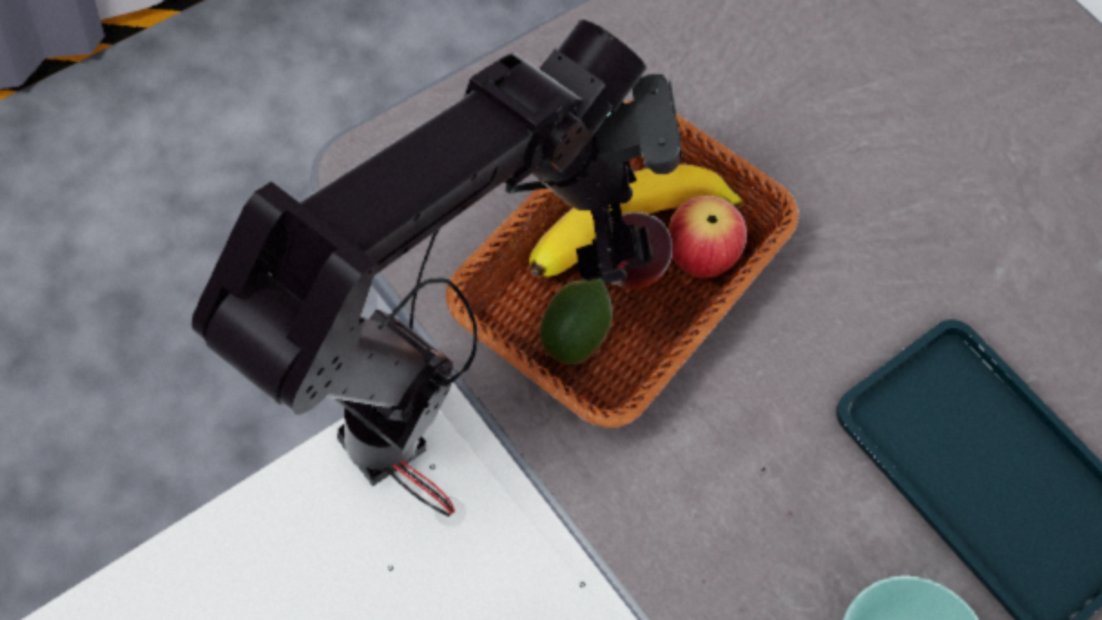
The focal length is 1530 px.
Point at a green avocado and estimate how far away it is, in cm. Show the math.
Position in the image: (573, 305)
Endpoints: (576, 281), (576, 364)
Size in pixels = 364 − 281 = 83 px
Physical size ≈ 7.1 cm
Depth = focal length × physical size ÷ size in pixels = 1530 × 7.1 ÷ 83 = 130.9 cm
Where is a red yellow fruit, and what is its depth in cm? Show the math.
Position in the image: (698, 252)
Endpoints: (707, 195), (707, 277)
Size in pixels = 277 − 195 = 82 px
Physical size ≈ 7.2 cm
Depth = focal length × physical size ÷ size in pixels = 1530 × 7.2 ÷ 82 = 134.3 cm
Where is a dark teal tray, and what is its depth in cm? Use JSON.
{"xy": [952, 443], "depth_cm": 132.6}
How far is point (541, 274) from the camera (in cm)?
134.0
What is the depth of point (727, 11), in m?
1.56
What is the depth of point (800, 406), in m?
1.33
